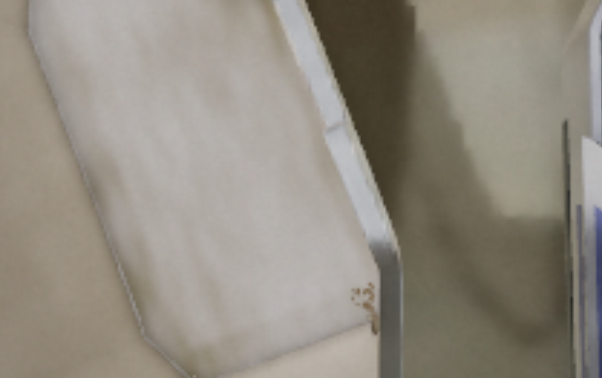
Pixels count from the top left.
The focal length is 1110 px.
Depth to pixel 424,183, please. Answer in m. 0.617 m.
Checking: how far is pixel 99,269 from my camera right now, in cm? I'd estimate 59.2 cm.
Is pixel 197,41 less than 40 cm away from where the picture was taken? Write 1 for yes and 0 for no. 0
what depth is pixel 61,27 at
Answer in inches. About 24.9 in from the camera.
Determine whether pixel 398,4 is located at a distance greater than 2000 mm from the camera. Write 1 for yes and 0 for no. 0
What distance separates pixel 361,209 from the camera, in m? The depth is 0.153 m.
